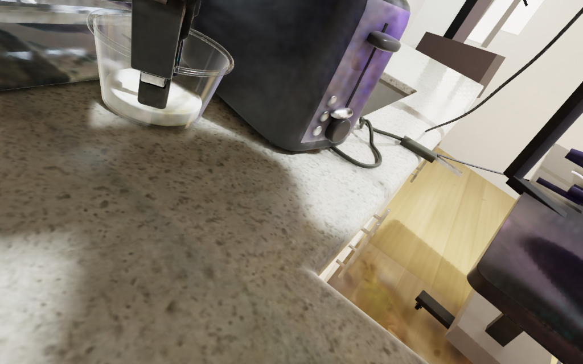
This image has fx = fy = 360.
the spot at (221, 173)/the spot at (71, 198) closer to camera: the spot at (71, 198)
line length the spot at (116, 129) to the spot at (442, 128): 681mm
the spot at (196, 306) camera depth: 215mm
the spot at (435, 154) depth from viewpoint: 572mm
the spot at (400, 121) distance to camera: 696mm
